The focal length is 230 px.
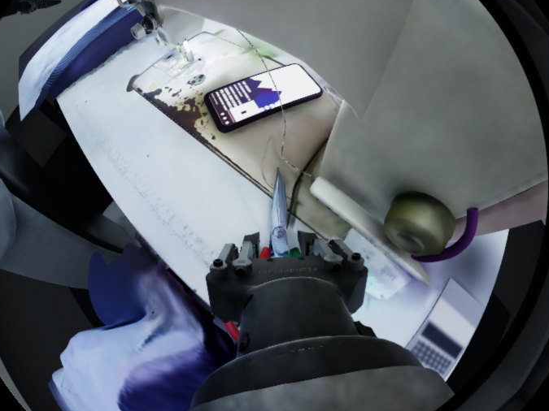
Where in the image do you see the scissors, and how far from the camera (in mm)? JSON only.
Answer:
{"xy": [281, 231], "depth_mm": 233}

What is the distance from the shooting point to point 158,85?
300 mm

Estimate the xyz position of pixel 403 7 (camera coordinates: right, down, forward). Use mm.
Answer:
(50, -76, 53)

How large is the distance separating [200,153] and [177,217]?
8.4cm

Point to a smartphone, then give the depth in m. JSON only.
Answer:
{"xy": [259, 88], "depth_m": 0.286}

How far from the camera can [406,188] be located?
0.137 m

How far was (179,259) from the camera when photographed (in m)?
0.232

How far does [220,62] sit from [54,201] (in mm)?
374

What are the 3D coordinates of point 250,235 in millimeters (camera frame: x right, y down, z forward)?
(-21, 27, 197)

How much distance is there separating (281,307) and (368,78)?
0.366 feet

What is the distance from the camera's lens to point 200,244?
237 millimetres

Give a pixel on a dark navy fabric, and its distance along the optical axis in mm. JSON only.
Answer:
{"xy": [94, 55], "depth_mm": 320}

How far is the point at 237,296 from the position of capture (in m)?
0.103

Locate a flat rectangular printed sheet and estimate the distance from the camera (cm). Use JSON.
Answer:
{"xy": [459, 312], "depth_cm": 21.4}

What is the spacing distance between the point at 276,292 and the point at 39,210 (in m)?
0.364

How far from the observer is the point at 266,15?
0.099 metres

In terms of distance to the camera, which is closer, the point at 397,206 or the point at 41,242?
the point at 397,206

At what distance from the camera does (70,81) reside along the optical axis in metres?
0.306

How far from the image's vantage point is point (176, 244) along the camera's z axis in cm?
23.6

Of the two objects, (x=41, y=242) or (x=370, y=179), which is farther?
(x=41, y=242)

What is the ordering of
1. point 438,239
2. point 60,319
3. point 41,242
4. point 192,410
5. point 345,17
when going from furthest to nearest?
point 60,319, point 41,242, point 438,239, point 345,17, point 192,410
